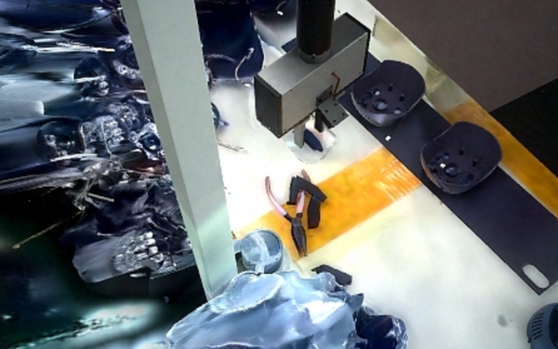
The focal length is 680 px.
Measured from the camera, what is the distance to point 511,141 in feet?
3.199

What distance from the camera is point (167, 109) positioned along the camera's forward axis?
0.469 m

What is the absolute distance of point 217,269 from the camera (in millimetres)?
722

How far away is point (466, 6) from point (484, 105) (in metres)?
0.376

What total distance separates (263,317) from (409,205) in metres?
0.300

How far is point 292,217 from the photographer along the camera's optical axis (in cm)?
91.7

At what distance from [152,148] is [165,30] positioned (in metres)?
0.539

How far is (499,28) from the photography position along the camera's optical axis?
2075mm

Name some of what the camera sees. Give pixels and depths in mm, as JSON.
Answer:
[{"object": "small rounded container", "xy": [264, 242], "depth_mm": 792}, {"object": "tall square post", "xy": [158, 49], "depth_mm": 421}]

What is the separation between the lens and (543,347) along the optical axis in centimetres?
79.4

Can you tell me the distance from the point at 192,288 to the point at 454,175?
0.385m

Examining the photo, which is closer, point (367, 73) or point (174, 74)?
point (174, 74)

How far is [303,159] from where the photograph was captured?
0.963 m

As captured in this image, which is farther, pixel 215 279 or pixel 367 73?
pixel 367 73

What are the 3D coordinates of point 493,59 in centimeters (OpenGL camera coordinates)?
(62.1, 33.3, -201.3)

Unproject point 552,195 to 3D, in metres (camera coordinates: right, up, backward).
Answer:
(0.365, -0.029, -0.929)

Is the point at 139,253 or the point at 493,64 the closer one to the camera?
the point at 139,253

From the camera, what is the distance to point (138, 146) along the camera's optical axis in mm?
903
